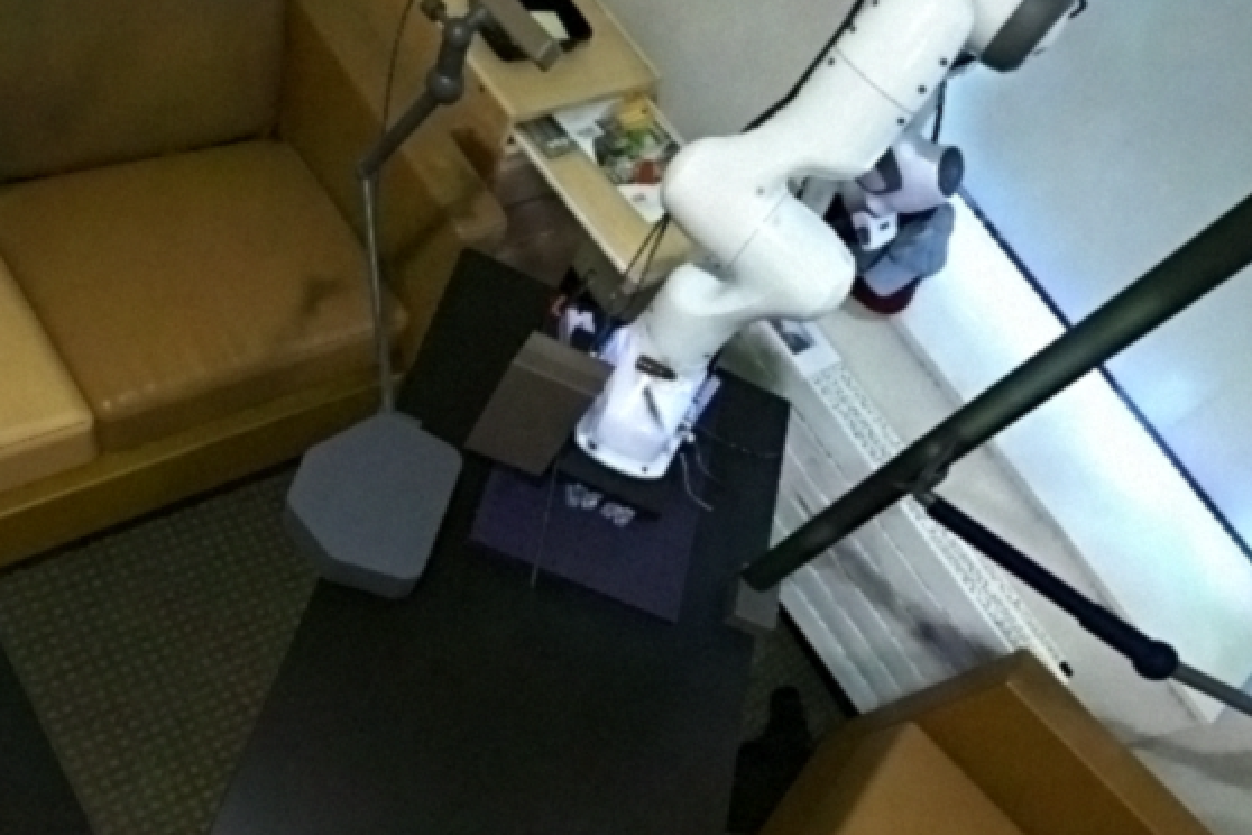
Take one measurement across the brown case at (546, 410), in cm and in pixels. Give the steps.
True size ~ 10.3 cm
Endpoints: (500, 383), (574, 427)
Size in the image = sqrt((574 - 500)**2 + (427 - 383)**2) = 86 px
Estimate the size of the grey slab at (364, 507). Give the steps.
True size ~ 22.2 cm
Endpoints: (337, 583), (397, 417)
Size in the image = sqrt((397 - 337)**2 + (583 - 417)**2) = 177 px
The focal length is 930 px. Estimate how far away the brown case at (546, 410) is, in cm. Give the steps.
Depth = focal length * true size / size in the image = 930 * 10.3 / 86 = 111.4 cm
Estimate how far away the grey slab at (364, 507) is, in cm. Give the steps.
Depth = focal length * true size / size in the image = 930 * 22.2 / 177 = 116.6 cm
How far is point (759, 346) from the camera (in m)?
1.878
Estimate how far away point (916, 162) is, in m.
1.335
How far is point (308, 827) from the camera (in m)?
1.033
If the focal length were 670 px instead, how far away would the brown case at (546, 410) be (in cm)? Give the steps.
Depth = focal length * true size / size in the image = 670 * 10.3 / 86 = 80.2 cm
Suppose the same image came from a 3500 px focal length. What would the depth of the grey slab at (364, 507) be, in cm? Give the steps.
Depth = focal length * true size / size in the image = 3500 * 22.2 / 177 = 439.0 cm
